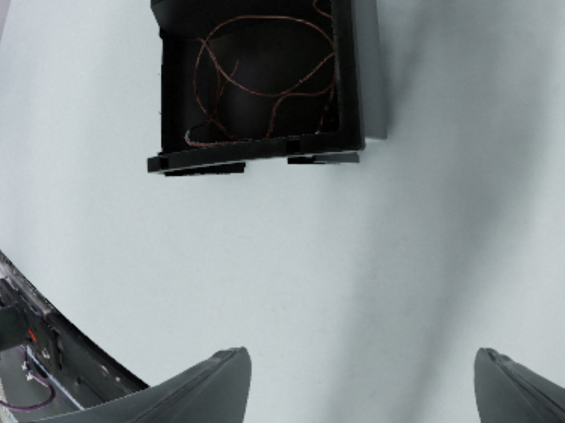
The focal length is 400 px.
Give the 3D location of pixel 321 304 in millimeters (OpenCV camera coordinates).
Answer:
(27, 68, 283)

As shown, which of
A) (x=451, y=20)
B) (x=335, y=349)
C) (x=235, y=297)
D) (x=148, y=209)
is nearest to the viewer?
(x=451, y=20)

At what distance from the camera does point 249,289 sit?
315mm

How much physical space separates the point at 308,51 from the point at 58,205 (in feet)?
1.247

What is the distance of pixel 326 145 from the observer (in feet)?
0.595

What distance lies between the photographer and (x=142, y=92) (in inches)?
14.20

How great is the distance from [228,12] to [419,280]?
0.226 m

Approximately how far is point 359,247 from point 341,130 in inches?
4.31

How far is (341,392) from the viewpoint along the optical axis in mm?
284

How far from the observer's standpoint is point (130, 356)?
41.4 cm

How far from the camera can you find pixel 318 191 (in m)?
0.275

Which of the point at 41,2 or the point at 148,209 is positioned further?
the point at 41,2

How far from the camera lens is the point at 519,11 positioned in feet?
0.635

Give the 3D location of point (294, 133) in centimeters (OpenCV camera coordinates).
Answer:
(0.8, -5.4, 27.5)

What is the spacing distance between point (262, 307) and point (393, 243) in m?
0.119

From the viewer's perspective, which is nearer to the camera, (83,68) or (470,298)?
(470,298)

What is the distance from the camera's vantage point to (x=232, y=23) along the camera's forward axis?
10.93 inches

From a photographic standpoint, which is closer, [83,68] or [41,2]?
[83,68]

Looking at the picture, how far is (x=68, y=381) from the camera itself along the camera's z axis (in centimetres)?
50.8

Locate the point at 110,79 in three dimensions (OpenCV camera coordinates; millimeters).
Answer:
(-189, -135, 387)

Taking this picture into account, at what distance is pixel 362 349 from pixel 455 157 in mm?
149

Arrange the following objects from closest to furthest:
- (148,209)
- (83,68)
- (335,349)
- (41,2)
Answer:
(335,349) < (148,209) < (83,68) < (41,2)

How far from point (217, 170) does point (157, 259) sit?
5.66 inches
